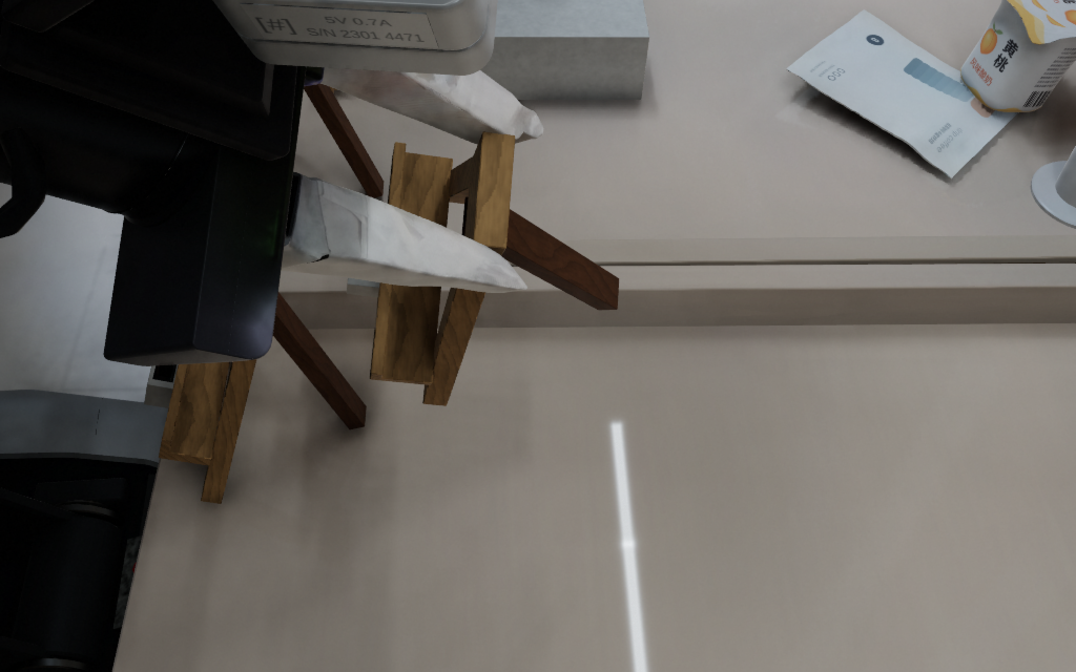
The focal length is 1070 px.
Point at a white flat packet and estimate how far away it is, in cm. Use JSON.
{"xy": [940, 121], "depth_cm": 63.7}
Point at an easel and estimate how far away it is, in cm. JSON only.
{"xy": [492, 218], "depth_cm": 28.6}
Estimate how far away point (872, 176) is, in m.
0.625
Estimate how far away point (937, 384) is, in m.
0.533
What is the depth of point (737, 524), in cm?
48.0
